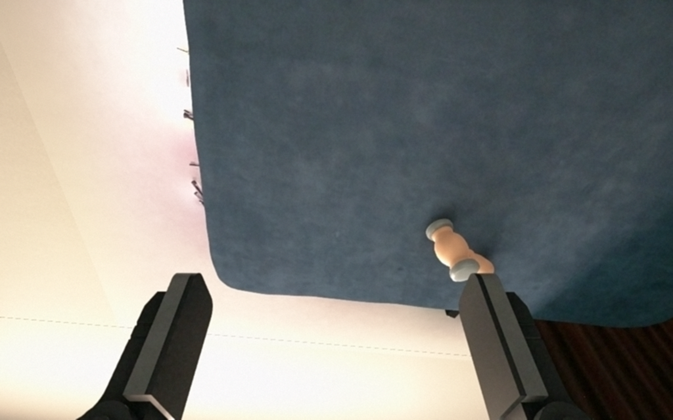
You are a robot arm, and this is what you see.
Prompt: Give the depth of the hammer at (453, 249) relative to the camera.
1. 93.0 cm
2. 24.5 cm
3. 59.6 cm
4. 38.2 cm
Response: 4

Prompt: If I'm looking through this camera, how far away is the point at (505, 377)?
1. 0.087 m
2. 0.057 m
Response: 1

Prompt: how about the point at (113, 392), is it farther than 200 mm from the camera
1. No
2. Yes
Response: 1

